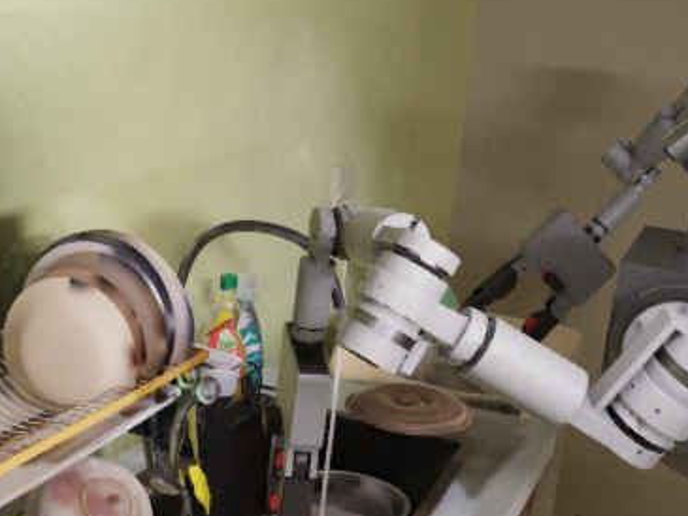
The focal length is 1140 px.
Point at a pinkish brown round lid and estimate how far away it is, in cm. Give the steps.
Position in the image: (423, 417)
Opposite edges: (347, 408), (471, 408)
Size in the image = 471 - 347 = 124 px
True size ≈ 25.8 cm
Depth = focal length × true size / size in the image = 1140 × 25.8 / 124 = 237.2 cm
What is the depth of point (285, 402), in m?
1.534
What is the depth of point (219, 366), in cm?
207.1
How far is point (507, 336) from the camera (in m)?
1.212
